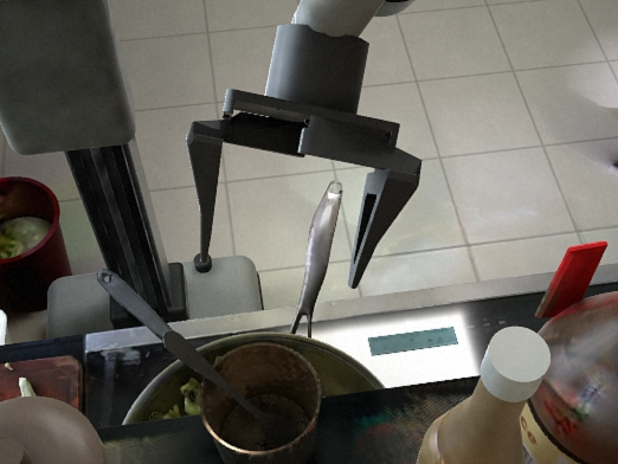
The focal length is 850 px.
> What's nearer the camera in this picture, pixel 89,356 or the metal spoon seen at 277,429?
metal spoon seen at 277,429
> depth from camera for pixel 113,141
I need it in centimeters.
116.0
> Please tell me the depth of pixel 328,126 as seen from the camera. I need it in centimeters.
48.6
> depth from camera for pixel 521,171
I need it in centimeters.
235.2
